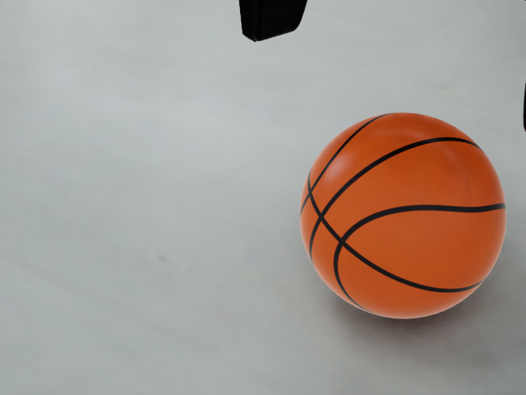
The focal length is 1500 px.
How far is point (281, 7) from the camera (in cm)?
43.2
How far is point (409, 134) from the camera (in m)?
0.42
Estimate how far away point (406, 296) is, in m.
0.42
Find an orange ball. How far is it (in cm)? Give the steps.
Position in the image: (418, 242)
Opposite edges: (329, 142), (476, 289)
Size in the image = √((476 − 329)² + (289 − 142)²) = 208 px
True size ≈ 5.8 cm
Distance from the camera = focal length × true size ÷ size in the image = 1500 × 5.8 ÷ 208 = 41.8 cm
